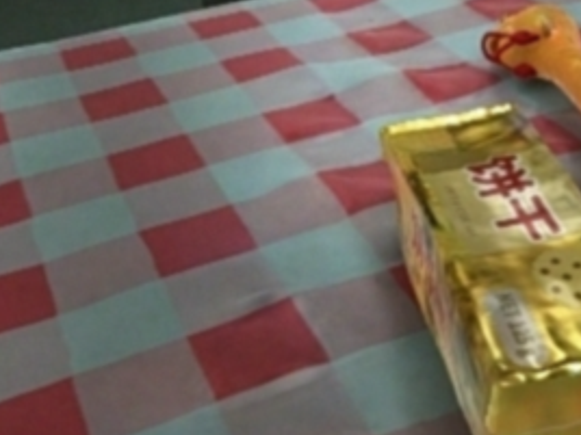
Prompt: Report the depth value at the yellow wrapped snack pack at (465, 193).
A. 0.716 metres
B. 0.343 metres
C. 0.165 metres
D. 0.079 metres
Response: B

Prompt: how far away is the spot at pixel (163, 198) from the camera in this shot
A. 0.995 metres
B. 0.212 metres
C. 0.098 metres
D. 0.460 metres
Response: D

Prompt: How far back from the lens is the spot at pixel (183, 206)?
A. 0.451 metres
B. 0.695 metres
Response: A

Prompt: How far back from the lens is the spot at pixel (287, 351)?
A. 0.250 metres
B. 0.507 metres
C. 0.356 metres
D. 0.723 metres
Response: C

Prompt: How much further from the lens than the spot at pixel (538, 349) is the spot at pixel (131, 304)?
A. 0.126 metres
B. 0.202 metres
Response: A

